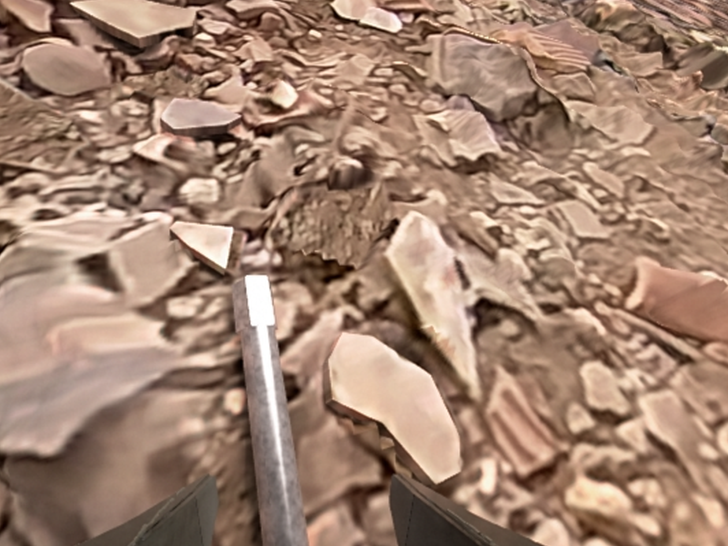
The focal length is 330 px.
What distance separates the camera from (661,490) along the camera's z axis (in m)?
0.201

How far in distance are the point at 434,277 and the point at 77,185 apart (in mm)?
189

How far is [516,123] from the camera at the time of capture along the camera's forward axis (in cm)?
32.1

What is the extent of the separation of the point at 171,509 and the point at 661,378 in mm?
266

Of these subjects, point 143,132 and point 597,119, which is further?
point 597,119

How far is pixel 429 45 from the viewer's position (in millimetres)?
346

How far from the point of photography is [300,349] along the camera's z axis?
15.2cm

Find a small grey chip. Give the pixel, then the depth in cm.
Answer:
(182, 111), 17.5 cm

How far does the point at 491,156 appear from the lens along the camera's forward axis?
0.293 metres

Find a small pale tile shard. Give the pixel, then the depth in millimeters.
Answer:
[199, 241], 147 millimeters

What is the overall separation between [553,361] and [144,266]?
0.219 metres

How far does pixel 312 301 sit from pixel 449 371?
2.85 inches

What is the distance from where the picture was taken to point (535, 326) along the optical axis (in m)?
0.213

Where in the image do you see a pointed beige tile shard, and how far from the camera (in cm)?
(134, 15), 19.6 cm

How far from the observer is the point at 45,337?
99mm

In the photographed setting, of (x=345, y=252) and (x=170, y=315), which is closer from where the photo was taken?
(x=170, y=315)

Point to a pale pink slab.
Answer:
(361, 387)

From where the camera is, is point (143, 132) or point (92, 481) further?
point (143, 132)

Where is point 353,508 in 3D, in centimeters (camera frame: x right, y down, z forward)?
(-0.8, 8.9, 13.9)

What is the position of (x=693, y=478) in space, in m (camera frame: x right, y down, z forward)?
(0.149, 0.095, 0.204)

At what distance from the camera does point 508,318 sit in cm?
20.5
